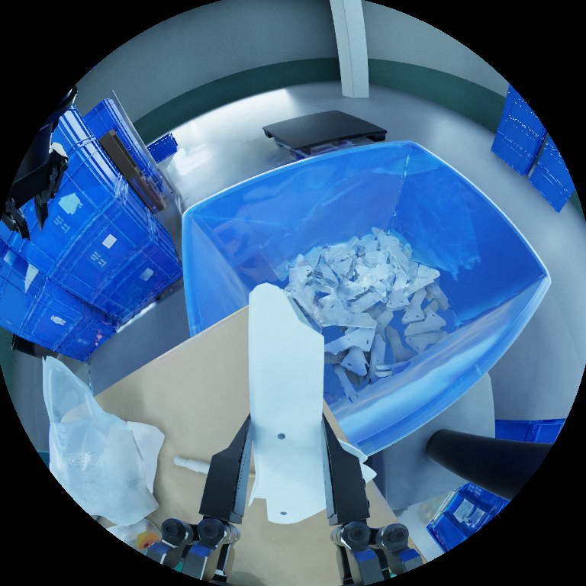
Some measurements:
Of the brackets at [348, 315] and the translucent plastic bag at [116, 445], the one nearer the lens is the translucent plastic bag.
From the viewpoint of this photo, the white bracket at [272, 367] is 8.5 cm away.
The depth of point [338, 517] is 3.7 cm.
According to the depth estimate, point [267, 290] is 8.9 cm from the camera.
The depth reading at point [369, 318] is 46.9 cm.
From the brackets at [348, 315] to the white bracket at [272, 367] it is 42.8 cm.
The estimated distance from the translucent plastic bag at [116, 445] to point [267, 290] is 30.1 cm.
